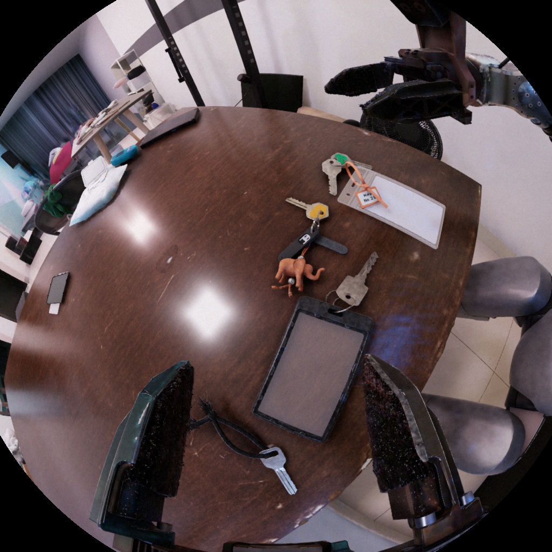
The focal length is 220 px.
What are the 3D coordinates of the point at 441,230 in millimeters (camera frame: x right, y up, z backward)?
(176, 48, -183)

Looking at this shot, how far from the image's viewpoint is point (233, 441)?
14.9 cm

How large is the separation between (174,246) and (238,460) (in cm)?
23.8

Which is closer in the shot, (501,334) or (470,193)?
(470,193)

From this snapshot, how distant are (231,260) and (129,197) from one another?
0.278 meters

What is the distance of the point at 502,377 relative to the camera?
1.866 feet

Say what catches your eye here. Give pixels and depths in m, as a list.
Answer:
- black framed card holder (309, 374): 0.160 m
- key (278, 464): 0.132 m
- keychain (314, 209): 0.216 m
- clear badge holder (411, 208): 0.196 m
- blue timer (126, 153): 0.368 m
- white package (109, 178): 0.336 m

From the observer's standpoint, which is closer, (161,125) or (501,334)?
(161,125)

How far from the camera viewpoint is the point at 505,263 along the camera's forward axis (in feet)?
0.685

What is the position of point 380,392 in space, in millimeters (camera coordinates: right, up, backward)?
(37, -41, -63)

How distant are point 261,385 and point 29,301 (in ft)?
2.198

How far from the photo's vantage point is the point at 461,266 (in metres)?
0.165

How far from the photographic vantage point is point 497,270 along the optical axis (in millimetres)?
220

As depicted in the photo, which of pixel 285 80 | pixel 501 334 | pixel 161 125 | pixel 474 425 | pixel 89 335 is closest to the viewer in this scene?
pixel 474 425

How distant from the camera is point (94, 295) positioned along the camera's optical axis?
24.9 centimetres

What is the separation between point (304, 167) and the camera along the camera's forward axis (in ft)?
0.826

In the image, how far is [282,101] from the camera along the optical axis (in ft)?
3.557

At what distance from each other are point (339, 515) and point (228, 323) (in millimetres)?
967
